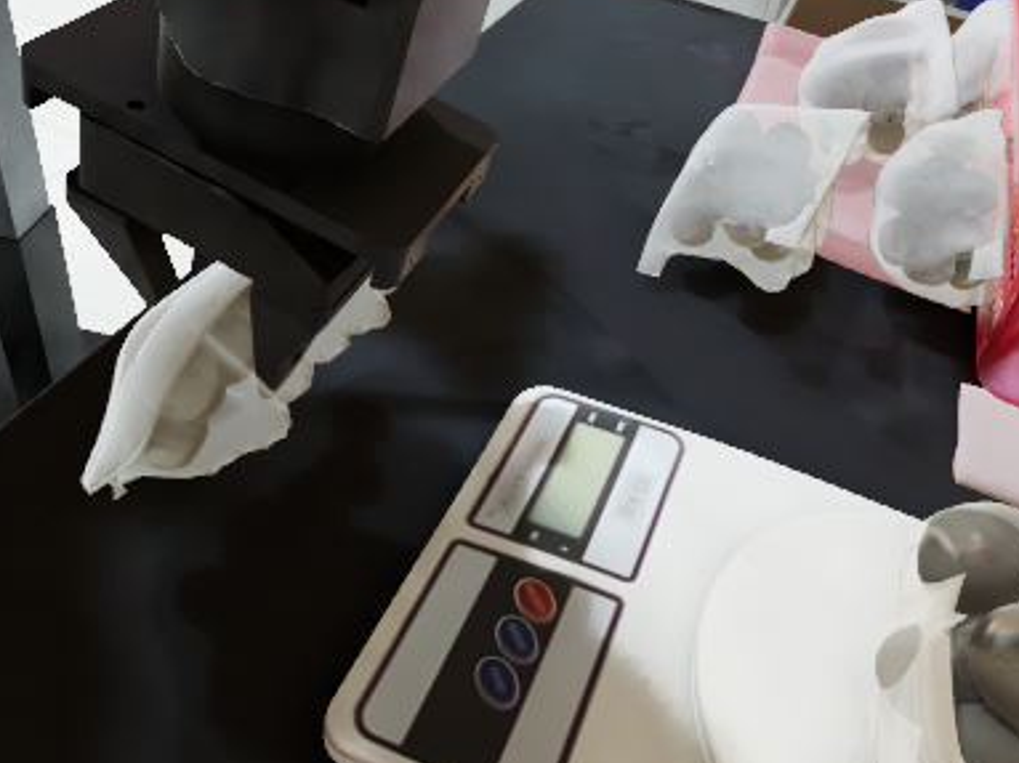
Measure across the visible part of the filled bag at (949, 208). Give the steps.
Physical span ≈ 6.3 cm
Endpoints: (873, 208), (1007, 208)
Apparent span = 1007 − 873 = 134 px
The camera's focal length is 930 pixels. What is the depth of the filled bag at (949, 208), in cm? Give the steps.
Distance from the camera = focal length × physical span ÷ apparent span = 930 × 6.3 ÷ 134 = 43.7 cm
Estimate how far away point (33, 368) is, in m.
0.74
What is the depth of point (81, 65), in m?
0.22
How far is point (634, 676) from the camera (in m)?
0.27
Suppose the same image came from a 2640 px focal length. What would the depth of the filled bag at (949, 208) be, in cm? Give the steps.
Distance from the camera = focal length × physical span ÷ apparent span = 2640 × 6.3 ÷ 134 = 124.1 cm
